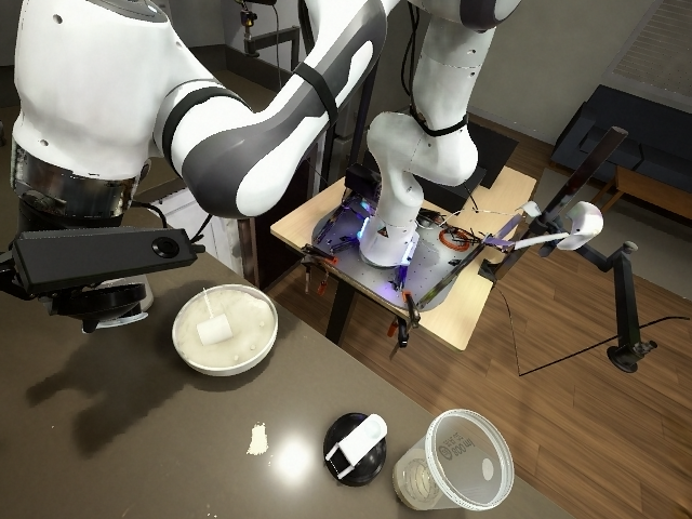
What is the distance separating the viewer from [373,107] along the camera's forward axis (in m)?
1.495

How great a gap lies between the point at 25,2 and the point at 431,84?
51.3 centimetres

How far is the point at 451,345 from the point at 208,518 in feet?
2.037

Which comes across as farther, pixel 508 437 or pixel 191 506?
pixel 508 437

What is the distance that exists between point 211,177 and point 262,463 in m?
0.409

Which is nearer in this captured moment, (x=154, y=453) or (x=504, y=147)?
(x=154, y=453)

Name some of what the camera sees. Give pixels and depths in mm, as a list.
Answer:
- white bowl (253, 361): 470 mm
- black shaker lid (345, 454): 422 mm
- white scoop (212, 328): 491 mm
- clear blender bottle (469, 479): 384 mm

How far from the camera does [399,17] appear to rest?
1274mm

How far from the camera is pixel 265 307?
54.5 centimetres

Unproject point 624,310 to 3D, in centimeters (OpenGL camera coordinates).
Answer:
(52.8, -9.7, -56.8)

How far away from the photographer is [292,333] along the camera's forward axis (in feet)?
1.915

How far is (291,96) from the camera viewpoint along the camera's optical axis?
10.48 inches

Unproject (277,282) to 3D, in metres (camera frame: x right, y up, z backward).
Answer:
(-0.404, -0.137, -1.763)

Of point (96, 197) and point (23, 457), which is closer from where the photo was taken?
point (96, 197)

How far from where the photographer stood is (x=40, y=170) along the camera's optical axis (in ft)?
0.774

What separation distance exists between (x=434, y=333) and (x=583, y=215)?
0.487m

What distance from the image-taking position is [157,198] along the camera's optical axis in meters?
0.830

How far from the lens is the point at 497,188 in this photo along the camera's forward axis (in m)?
1.399
